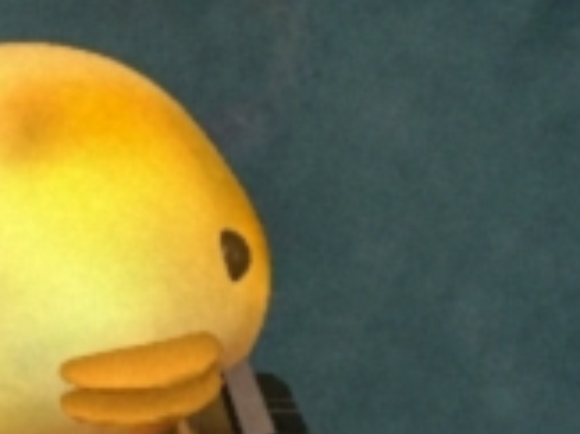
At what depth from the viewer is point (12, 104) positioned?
0.592ft

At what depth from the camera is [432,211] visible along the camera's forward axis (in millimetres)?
378

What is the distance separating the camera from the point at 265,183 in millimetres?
366

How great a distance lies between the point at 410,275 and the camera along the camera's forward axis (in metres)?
0.384

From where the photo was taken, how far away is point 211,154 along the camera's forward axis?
0.204 m

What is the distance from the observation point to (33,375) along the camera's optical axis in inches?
6.70

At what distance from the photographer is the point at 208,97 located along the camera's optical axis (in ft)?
1.163

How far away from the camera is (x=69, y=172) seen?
0.575 ft

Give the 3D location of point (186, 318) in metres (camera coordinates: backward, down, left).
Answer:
(-0.177, 0.015, 0.016)

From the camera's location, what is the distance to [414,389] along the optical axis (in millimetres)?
397

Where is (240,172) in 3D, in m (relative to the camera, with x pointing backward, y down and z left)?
(-0.364, -0.014, 0.016)

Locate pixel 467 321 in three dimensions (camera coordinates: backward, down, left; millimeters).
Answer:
(-392, 34, -55)
